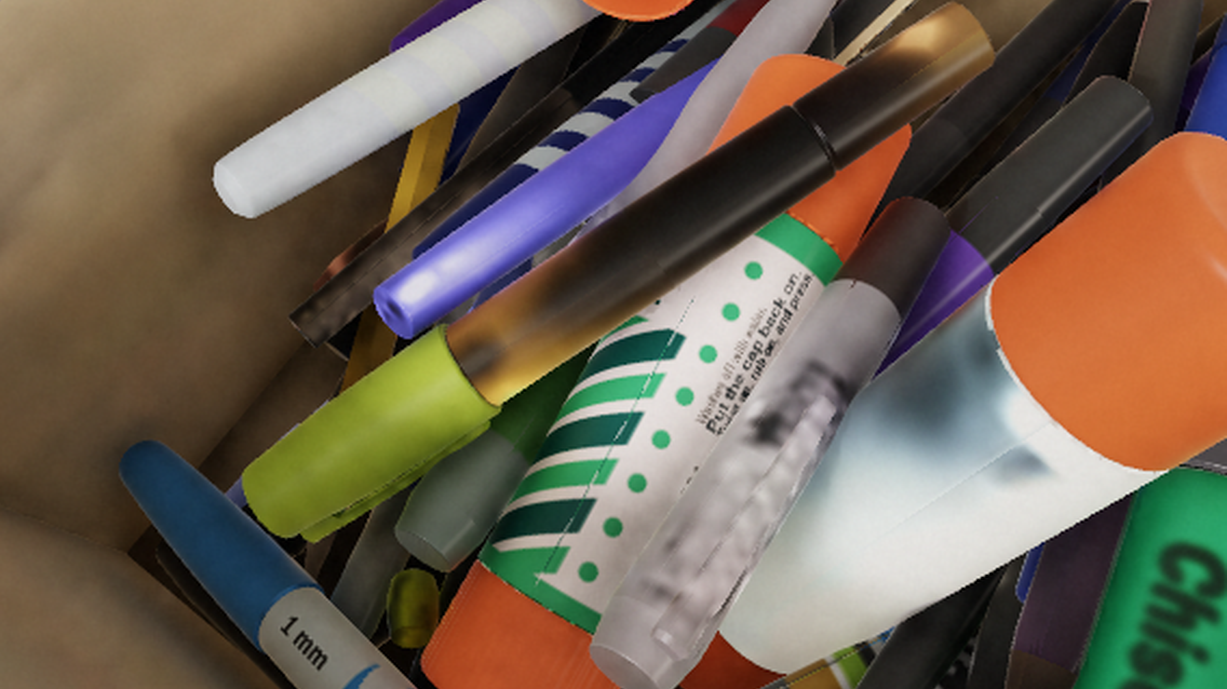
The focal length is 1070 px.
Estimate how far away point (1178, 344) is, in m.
0.096
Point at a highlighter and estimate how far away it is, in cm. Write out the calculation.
Location: (646, 236)
Edge pixels: (697, 162), (747, 237)
Apparent span = sqrt((747 - 697)^2 + (237 - 162)^2) = 90 px
Physical span: about 1.2 cm
Distance from the camera = focal length * physical span / apparent span = 1070 * 1.2 / 90 = 14.3 cm
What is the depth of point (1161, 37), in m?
0.168
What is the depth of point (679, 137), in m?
0.165
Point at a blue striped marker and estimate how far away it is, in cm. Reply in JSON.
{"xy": [204, 525], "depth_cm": 16.9}
